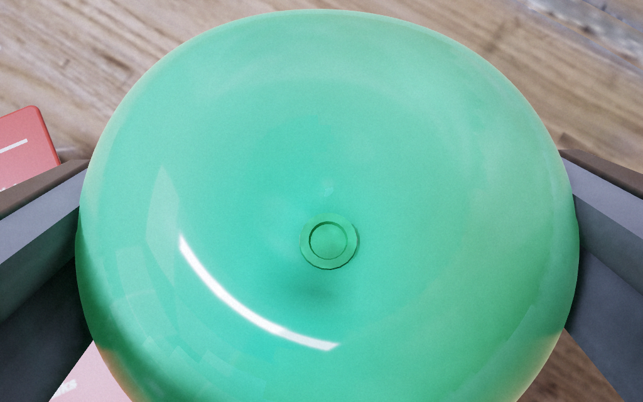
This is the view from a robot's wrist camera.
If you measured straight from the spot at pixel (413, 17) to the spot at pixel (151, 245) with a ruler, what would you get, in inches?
Around 9.2 in, point to point.
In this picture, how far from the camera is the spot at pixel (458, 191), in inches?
The spot at pixel (458, 191) sits about 2.8 in away.
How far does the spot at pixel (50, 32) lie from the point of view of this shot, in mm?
Around 279 mm.
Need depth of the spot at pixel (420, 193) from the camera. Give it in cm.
Maybe 7.2 cm.
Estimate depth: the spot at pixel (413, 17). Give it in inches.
Close to 11.0 in.
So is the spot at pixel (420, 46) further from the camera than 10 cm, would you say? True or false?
false
